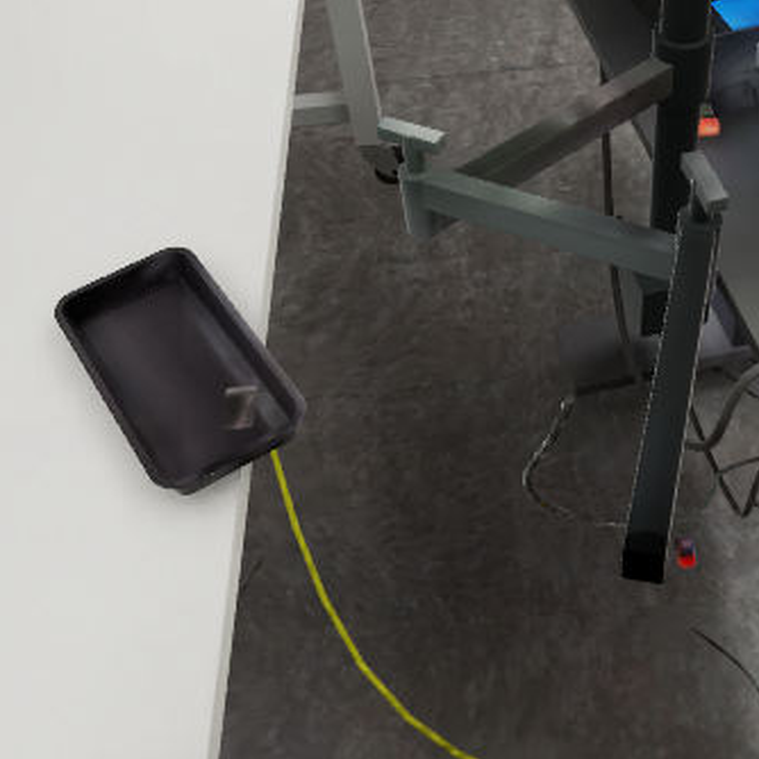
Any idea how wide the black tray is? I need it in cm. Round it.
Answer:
Approximately 12cm.
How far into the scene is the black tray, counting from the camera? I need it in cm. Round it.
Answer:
91cm or so.
